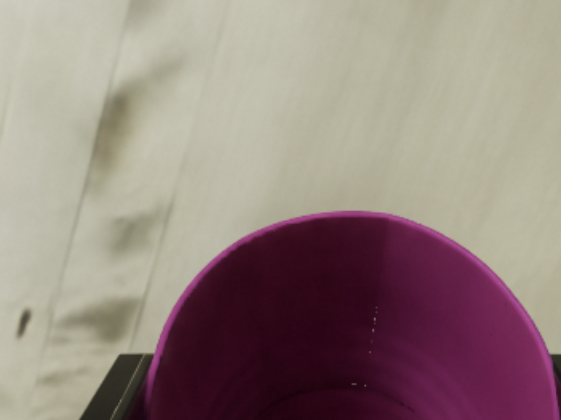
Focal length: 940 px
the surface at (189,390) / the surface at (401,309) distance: 4.8 cm.
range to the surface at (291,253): 18.7 cm.
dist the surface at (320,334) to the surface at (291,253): 3.1 cm.
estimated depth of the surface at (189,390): 18.2 cm.
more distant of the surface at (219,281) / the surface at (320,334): The surface at (320,334).
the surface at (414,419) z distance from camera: 22.0 cm.
